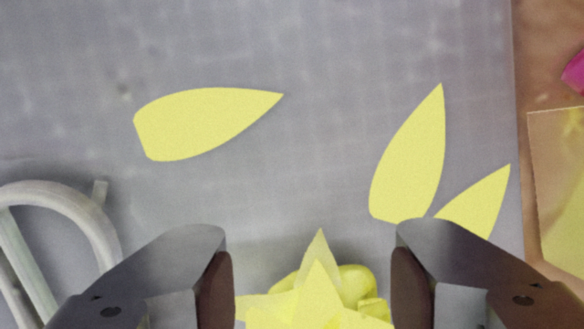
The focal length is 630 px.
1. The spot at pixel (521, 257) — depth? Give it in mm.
265
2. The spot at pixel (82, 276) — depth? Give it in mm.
269
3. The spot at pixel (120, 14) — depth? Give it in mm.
238
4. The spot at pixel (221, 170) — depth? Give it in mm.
255
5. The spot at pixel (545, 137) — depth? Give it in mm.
251
